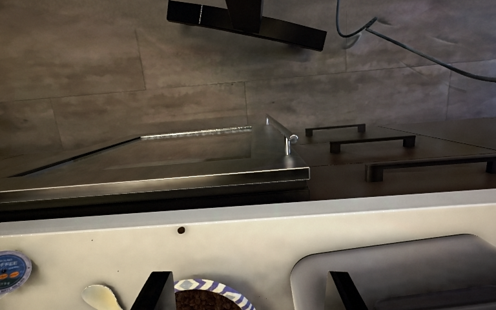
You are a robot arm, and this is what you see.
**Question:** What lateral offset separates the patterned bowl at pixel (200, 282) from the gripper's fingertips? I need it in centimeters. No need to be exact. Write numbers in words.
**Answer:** left by five centimetres

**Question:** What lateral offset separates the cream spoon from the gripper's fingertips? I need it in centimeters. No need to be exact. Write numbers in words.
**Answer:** left by nineteen centimetres

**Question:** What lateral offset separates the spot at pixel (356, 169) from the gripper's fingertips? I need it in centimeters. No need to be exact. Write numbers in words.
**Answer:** right by twenty-one centimetres

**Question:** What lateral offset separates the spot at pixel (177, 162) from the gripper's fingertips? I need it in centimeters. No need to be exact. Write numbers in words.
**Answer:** left by thirteen centimetres

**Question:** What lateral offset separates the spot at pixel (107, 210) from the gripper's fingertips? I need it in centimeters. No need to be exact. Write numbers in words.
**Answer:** left by twenty-one centimetres

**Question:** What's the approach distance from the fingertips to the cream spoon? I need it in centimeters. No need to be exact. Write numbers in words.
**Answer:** seventeen centimetres

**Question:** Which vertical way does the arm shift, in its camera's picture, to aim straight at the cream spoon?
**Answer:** down

